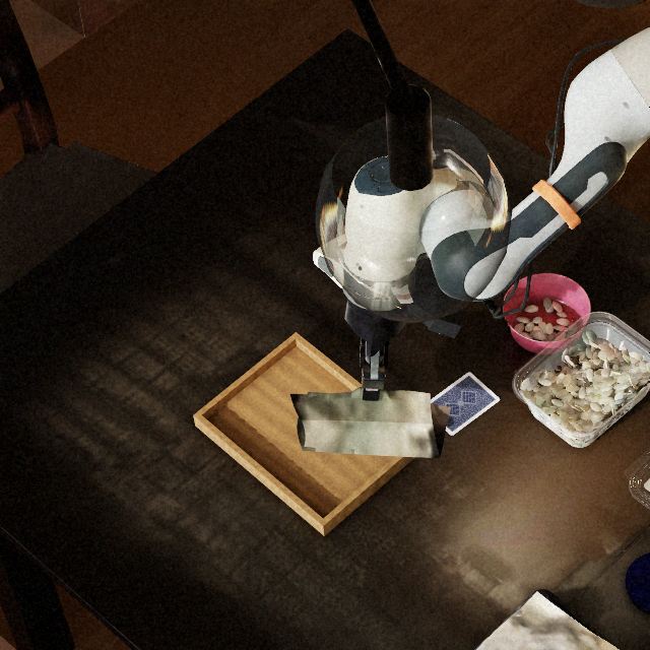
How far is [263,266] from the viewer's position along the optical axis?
291.2 centimetres

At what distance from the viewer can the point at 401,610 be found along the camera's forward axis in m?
2.564

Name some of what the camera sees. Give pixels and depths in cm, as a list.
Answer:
- pink bowl [553,288]: 282.6 cm
- clear container [558,361]: 273.3 cm
- napkin [349,414]: 259.3 cm
- wooden tray wall [304,512]: 263.9 cm

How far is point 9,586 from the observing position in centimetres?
314.6

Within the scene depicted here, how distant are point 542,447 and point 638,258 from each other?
0.347m

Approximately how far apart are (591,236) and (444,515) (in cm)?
50.8

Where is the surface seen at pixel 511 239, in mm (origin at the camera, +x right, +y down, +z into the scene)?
(212, -98, 2332)

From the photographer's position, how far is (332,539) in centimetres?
263.3

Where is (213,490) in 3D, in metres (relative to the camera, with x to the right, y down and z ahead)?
(-0.146, 0.217, 2.690)

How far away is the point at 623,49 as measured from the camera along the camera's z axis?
2.357 meters

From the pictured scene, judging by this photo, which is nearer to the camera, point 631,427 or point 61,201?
point 631,427

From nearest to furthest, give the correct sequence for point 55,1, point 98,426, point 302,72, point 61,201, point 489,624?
1. point 489,624
2. point 98,426
3. point 302,72
4. point 61,201
5. point 55,1

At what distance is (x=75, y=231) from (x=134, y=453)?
2.389ft

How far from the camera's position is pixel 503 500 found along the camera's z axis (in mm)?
2652

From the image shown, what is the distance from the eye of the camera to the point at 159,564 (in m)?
2.628

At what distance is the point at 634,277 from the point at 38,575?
3.406 ft

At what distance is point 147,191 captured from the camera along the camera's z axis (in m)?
3.012

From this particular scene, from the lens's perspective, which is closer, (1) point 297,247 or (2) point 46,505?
(2) point 46,505
